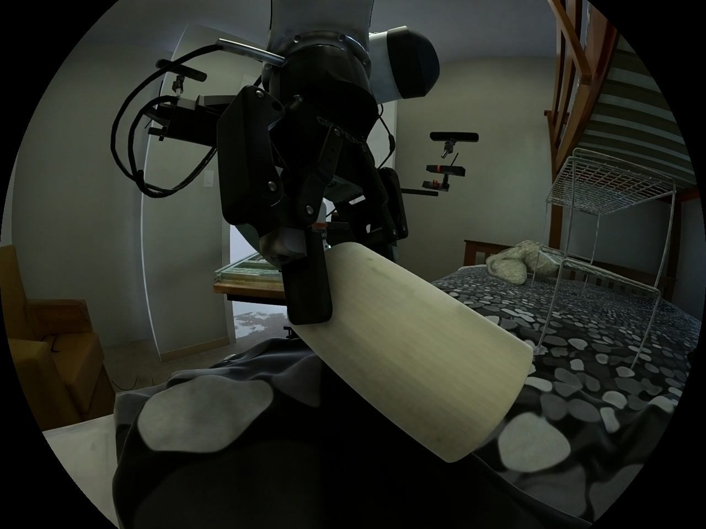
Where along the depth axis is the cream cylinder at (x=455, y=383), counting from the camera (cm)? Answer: 6.7 cm
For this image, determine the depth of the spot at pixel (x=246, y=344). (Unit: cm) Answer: 171.9 cm
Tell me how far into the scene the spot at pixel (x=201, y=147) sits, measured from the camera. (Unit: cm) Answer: 127.3 cm
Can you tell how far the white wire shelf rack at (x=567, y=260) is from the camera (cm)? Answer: 29.0 cm
